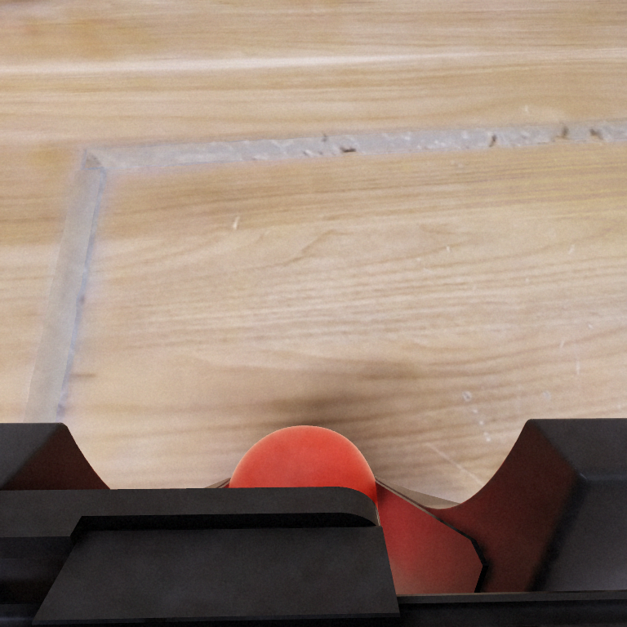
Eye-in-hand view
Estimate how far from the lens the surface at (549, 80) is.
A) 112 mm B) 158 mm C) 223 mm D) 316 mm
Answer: D)
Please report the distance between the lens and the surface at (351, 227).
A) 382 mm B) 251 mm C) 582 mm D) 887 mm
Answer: B)
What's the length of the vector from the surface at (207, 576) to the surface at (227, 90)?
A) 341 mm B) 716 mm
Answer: A)
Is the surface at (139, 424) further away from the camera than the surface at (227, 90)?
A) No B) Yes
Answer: A)
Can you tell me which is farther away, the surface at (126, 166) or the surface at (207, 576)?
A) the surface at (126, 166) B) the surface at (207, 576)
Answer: A)
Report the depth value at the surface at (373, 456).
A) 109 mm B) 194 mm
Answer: B)
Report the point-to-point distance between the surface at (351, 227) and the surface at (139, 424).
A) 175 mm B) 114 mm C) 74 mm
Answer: A)
